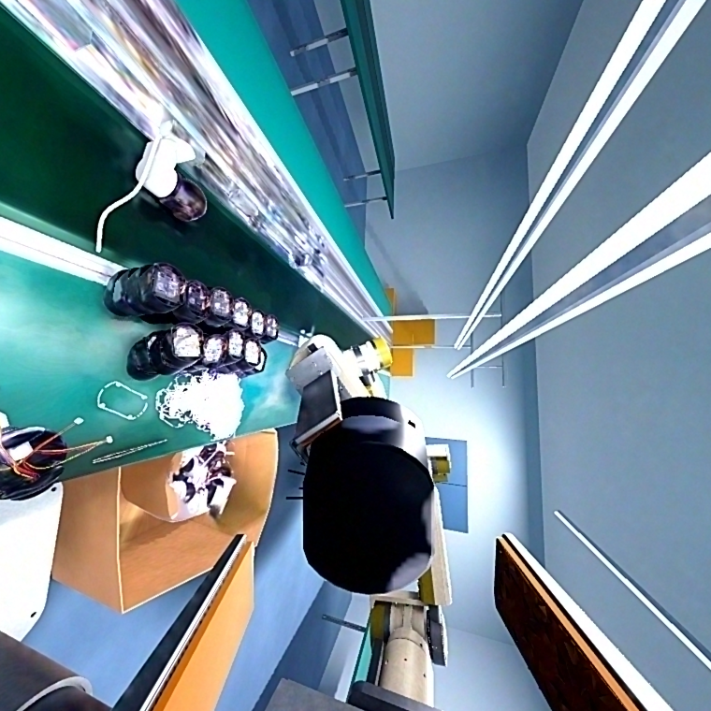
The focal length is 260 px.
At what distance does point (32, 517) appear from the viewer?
0.722 meters

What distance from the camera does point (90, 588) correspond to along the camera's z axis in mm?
942

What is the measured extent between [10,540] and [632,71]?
1752 millimetres

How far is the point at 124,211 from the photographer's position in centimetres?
52.3

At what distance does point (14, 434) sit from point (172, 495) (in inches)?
42.32

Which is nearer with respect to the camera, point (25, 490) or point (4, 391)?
point (25, 490)

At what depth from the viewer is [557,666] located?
0.063m

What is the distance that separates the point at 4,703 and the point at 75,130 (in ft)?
2.878

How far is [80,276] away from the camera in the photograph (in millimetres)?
452

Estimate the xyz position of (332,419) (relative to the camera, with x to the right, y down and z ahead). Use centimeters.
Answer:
(-1.2, 3.2, 12.8)

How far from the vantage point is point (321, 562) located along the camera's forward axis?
0.123 metres

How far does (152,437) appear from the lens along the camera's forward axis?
0.573 metres

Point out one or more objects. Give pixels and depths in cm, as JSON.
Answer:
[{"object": "white rail", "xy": [17, 236], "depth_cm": 38.2}]

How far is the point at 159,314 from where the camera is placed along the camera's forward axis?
1.755 ft

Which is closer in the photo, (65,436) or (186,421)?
(65,436)

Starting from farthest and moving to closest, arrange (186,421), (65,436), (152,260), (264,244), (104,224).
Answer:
(264,244) > (186,421) > (152,260) > (104,224) > (65,436)

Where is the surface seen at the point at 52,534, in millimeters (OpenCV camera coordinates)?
(-924, 546, 762)

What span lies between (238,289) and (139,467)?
102.4cm
